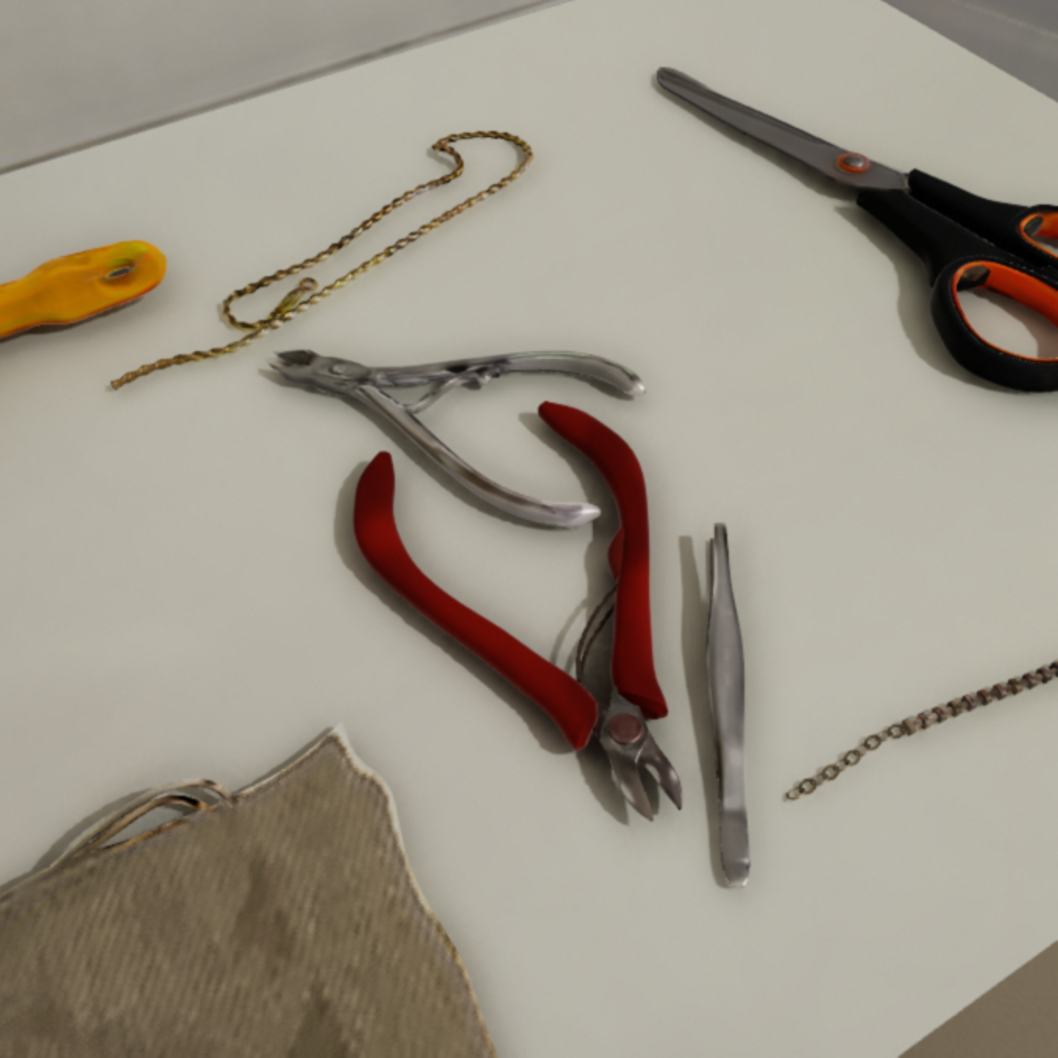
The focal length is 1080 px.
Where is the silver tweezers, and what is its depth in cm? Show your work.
Position in the image: (729, 682)
Edge pixels: (720, 522), (731, 887)
Size in pixels = √((731 − 720)² + (887 − 522)²) = 365 px
Actual size ≈ 8.9 cm
Depth = focal length × actual size / size in pixels = 1080 × 8.9 / 365 = 26.3 cm
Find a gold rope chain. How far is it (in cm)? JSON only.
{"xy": [292, 295], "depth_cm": 34.4}
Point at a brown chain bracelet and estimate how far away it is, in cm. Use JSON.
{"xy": [1002, 693], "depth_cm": 25.0}
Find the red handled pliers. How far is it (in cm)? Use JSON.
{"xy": [621, 717], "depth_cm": 24.2}
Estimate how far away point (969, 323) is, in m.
0.319
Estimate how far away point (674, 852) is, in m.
0.230
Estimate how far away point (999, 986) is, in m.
0.892
